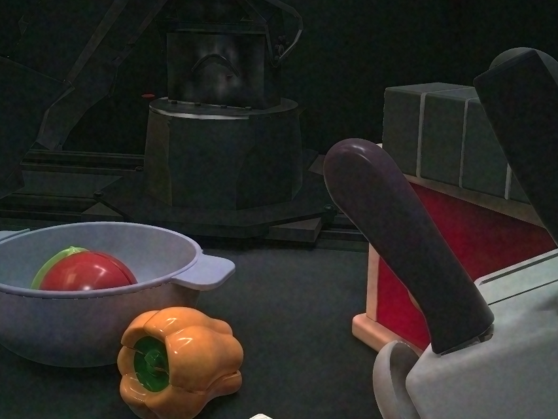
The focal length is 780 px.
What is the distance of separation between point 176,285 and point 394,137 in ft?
0.425

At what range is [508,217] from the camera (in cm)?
33.2

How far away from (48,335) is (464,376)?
24.5 centimetres

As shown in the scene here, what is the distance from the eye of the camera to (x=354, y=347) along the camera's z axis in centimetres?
42.8

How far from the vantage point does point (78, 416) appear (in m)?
0.356

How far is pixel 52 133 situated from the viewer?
0.189 metres

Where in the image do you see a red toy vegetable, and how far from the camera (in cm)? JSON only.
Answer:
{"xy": [116, 261], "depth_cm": 39.2}

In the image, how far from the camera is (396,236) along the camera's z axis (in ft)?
0.583

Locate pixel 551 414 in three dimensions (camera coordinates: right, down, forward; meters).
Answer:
(0.057, 0.043, 0.165)

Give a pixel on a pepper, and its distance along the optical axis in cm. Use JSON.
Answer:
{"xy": [193, 338], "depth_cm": 33.5}

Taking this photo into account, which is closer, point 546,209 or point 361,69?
point 546,209

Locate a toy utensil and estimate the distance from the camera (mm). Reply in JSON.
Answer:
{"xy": [517, 125], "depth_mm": 157}

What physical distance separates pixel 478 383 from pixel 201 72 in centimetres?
49.5

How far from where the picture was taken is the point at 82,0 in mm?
118

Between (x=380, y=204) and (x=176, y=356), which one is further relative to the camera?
(x=176, y=356)

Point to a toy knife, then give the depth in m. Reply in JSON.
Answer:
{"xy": [411, 253], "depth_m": 0.177}

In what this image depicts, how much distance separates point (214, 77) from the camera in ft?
2.057

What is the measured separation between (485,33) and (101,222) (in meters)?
0.429

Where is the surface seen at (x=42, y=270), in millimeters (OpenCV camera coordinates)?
(-129, 34, 426)

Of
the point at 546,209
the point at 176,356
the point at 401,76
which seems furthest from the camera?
the point at 401,76

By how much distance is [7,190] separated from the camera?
14.3 cm
